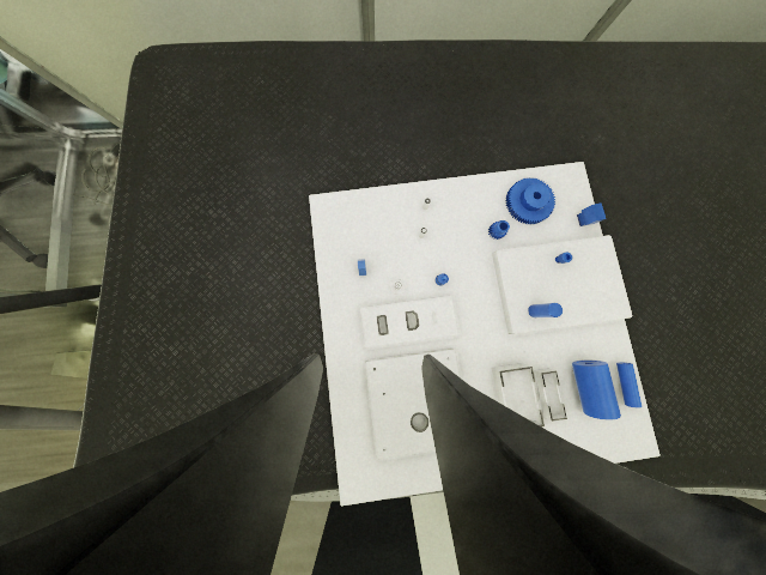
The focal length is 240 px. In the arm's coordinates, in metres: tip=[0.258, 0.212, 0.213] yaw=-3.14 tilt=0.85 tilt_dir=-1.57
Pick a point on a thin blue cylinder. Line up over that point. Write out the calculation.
Thin blue cylinder: pixel (630, 399)
Going straight down, the gripper lands at: (377, 334)
Offset right in the image ≈ 0.299 m
Offset up in the image ≈ -0.074 m
Image right, in the arm's axes = (cos(yaw), sin(yaw)) = (cos(-3.14), sin(-3.14)) = (-1.000, -0.002)
Image up, in the arm's axes = (-sin(yaw), cos(yaw)) = (0.002, -1.000)
Move = offset right × image right + offset up × image up = 0.299 × (-1.000, -0.002) + (-0.074) × (0.002, -1.000) = (-0.299, 0.073) m
Goal = tip + move = (0.258, 0.212) + (-0.299, 0.073) = (-0.041, 0.285) m
Distance to move = √((-0.299)² + 0.073²) = 0.308 m
Lined up already (within 0.02 m)? 0.308 ≥ 0.02, so no
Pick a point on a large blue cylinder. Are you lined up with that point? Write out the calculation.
Large blue cylinder: pixel (606, 406)
Going straight down, the gripper lands at: (377, 334)
Offset right in the image ≈ 0.251 m
Offset up in the image ≈ -0.075 m
Image right, in the arm's axes = (cos(yaw), sin(yaw)) = (cos(-3.14), sin(-3.14)) = (-1.000, -0.002)
Image up, in the arm's axes = (-sin(yaw), cos(yaw)) = (0.002, -1.000)
Move = offset right × image right + offset up × image up = 0.251 × (-1.000, -0.002) + (-0.075) × (0.002, -1.000) = (-0.251, 0.074) m
Goal = tip + move = (0.258, 0.212) + (-0.251, 0.074) = (0.007, 0.286) m
Distance to move = √((-0.251)² + 0.074²) = 0.262 m
Lined up (within 0.02 m)? 0.262 ≥ 0.02, so no
